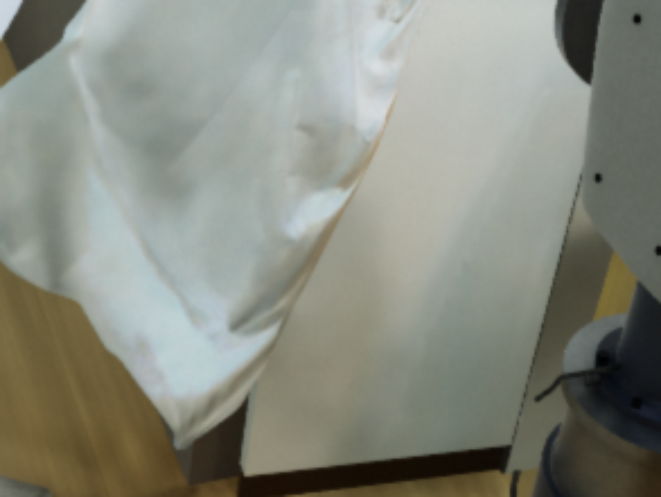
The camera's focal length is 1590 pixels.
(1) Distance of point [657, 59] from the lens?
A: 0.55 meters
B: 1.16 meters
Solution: B
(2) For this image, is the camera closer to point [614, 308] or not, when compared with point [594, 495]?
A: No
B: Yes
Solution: A
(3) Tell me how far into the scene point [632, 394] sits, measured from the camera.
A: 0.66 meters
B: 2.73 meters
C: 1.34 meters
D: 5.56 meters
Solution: C
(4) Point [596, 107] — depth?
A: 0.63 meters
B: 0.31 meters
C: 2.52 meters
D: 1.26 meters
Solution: D
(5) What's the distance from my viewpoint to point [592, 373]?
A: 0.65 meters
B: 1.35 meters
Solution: B
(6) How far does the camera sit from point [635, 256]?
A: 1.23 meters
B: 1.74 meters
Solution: A
